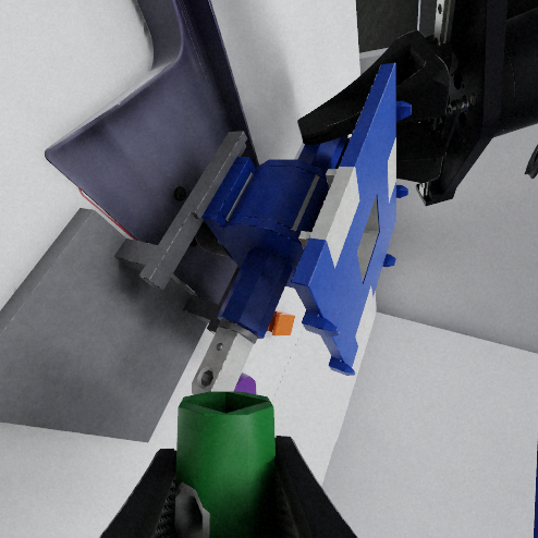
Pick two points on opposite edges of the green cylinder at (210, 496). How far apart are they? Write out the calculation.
Real span ~ 2.6 cm
Edges: (175, 496), (276, 496)
Span in the image = 276 - 175 = 101 px
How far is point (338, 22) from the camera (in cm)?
37.6
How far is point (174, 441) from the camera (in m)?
0.257
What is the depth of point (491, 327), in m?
0.829
